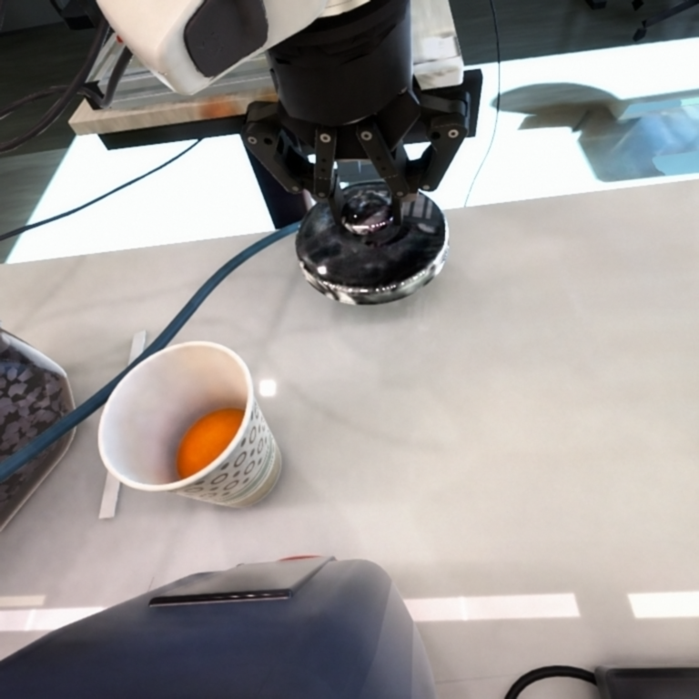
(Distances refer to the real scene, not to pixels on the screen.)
The direct distance between the spot at x=202, y=627 and the spot at x=469, y=441 works out to 0.25 meters.
From where the picture was taken, the spot at x=156, y=307 is about 0.43 meters away.
The distance of the small patterned paper cup @ x=178, y=376 from the spot at x=344, y=598 is about 0.19 meters.
Checking the spot at x=469, y=441 against the small patterned paper cup @ x=178, y=376, the one with less depth is the small patterned paper cup @ x=178, y=376.
From the lens, the thin flat strip @ x=105, y=510 is about 0.32 meters away.
In this image, the depth of the spot at x=202, y=627 is roughly 0.10 meters.
Of the spot at x=250, y=24 and the spot at x=232, y=359, nearest the camera position is the spot at x=250, y=24.
